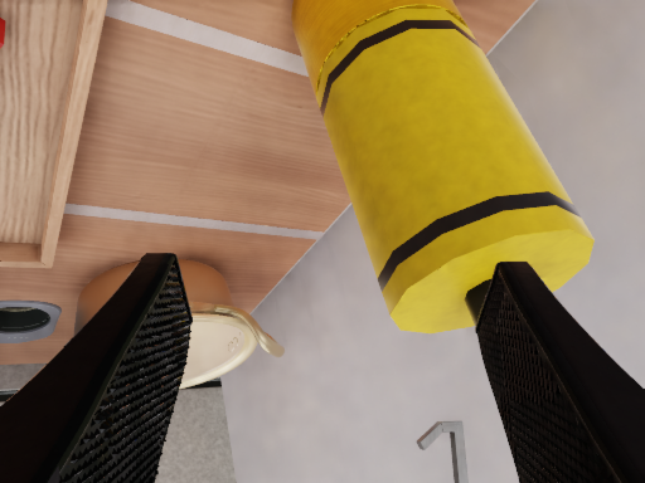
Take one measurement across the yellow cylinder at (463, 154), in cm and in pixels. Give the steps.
True span: about 7.5 cm
Endpoints: (352, 203), (527, 127)
Span in the image = sqrt((527 - 352)^2 + (203 - 127)^2) = 191 px
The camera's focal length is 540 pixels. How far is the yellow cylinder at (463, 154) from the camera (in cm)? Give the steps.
Depth = focal length * true span / span in the image = 540 * 7.5 / 191 = 21.2 cm
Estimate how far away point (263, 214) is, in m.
0.438
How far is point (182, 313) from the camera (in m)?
0.111
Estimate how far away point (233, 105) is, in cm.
33.1
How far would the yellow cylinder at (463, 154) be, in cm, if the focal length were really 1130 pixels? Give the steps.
Depth = focal length * true span / span in the image = 1130 * 7.5 / 191 = 44.4 cm
